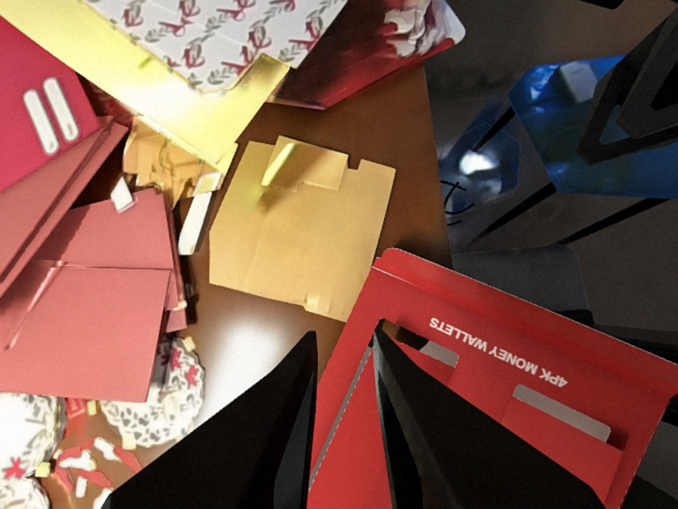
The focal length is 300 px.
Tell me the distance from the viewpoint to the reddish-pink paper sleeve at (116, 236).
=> 23.6 centimeters.
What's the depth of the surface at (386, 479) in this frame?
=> 18.6 centimeters.
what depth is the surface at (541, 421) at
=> 18.2 centimeters.
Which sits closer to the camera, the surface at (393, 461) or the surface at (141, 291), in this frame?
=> The surface at (393, 461).
